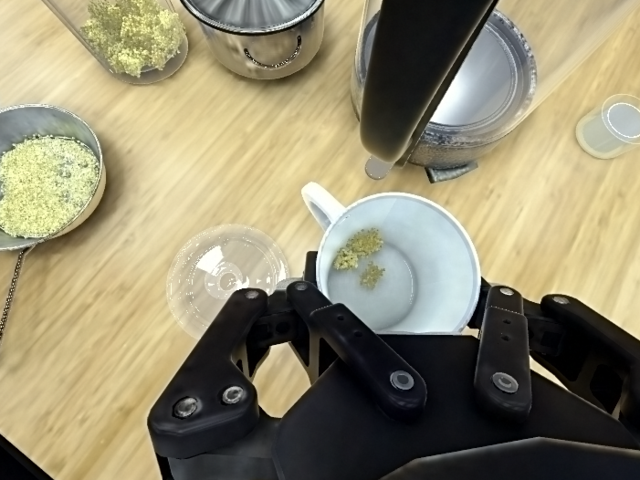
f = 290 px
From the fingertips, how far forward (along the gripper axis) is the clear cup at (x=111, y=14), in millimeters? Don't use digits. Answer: ninety-nine millimetres
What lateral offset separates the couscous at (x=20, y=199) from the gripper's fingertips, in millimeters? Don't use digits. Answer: left two hundred seventy-nine millimetres
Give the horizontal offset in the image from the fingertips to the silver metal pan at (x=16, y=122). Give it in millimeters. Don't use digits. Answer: left two hundred eighty-six millimetres
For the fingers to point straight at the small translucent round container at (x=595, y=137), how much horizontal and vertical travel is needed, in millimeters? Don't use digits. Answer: right two hundred ten millimetres, up sixty-five millimetres
